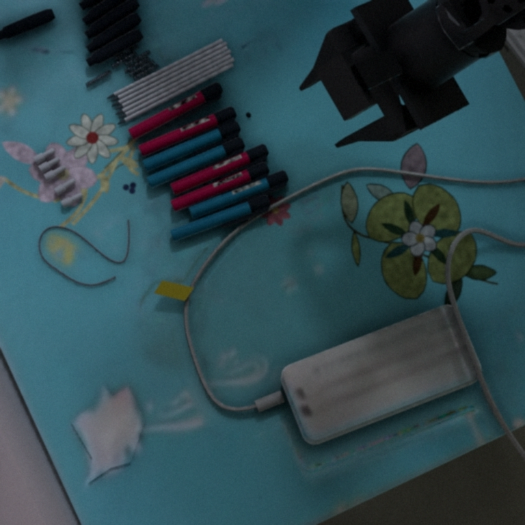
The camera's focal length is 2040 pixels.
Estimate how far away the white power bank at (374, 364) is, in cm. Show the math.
Actual size ≈ 6.7 cm
Opposite edges: (363, 335), (393, 414)
Apparent size = √((393 − 363)² + (414 − 335)²) = 85 px
Depth = focal length × actual size / apparent size = 2040 × 6.7 / 85 = 160.8 cm
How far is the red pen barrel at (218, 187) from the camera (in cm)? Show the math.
Actual size ≈ 8.4 cm
Opposite edges: (172, 206), (268, 168)
Apparent size = √((268 − 172)² + (206 − 168)²) = 103 px
Depth = focal length × actual size / apparent size = 2040 × 8.4 / 103 = 166.4 cm
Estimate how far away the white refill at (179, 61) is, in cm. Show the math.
Actual size ≈ 10.7 cm
Opposite edges: (106, 98), (222, 40)
Apparent size = √((222 − 106)² + (98 − 40)²) = 130 px
Depth = focal length × actual size / apparent size = 2040 × 10.7 / 130 = 167.9 cm
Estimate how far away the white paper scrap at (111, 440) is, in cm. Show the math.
Actual size ≈ 5.3 cm
Opposite edges: (93, 404), (123, 464)
Apparent size = √((123 − 93)² + (464 − 404)²) = 67 px
Depth = focal length × actual size / apparent size = 2040 × 5.3 / 67 = 161.4 cm
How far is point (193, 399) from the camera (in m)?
1.63
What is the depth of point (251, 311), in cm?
164.6
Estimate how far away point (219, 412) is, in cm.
163.1
